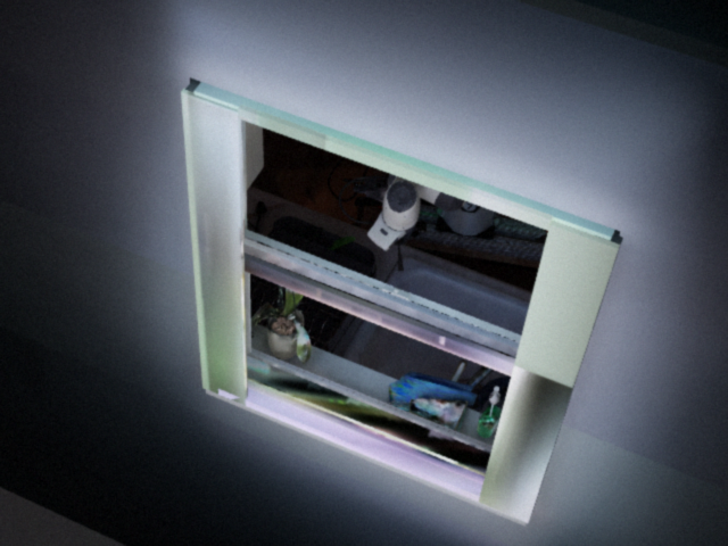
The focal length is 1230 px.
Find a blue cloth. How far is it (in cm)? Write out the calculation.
Pixel: (421, 388)
Opposite edges: (389, 386), (471, 389)
Size in pixels = sqrt((471 - 389)**2 + (389 - 386)**2) = 82 px
Actual size ~ 19.4 cm
Distance from the camera = focal length * actual size / size in pixels = 1230 * 19.4 / 82 = 291.0 cm
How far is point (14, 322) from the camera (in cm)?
309.3
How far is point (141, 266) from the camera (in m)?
2.654
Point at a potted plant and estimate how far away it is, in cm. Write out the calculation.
Pixel: (286, 327)
Opposite edges: (263, 303), (310, 343)
Size in pixels = sqrt((310 - 263)**2 + (343 - 303)**2) = 62 px
Actual size ~ 14.7 cm
Distance from the camera = focal length * actual size / size in pixels = 1230 * 14.7 / 62 = 291.6 cm
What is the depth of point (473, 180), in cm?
202.8
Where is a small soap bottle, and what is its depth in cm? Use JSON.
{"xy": [494, 403], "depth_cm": 269.4}
